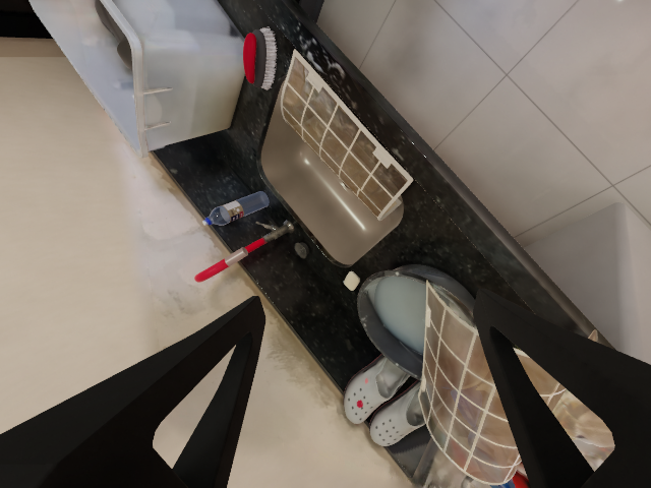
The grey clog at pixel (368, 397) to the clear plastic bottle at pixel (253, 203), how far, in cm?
70.0 centimeters
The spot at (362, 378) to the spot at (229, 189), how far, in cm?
78.1 centimeters
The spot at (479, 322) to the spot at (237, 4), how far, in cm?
89.3 centimeters
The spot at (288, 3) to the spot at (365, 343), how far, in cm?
94.4 centimeters
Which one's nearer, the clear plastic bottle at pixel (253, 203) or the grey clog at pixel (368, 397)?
the grey clog
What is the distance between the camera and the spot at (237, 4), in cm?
69.3 centimeters
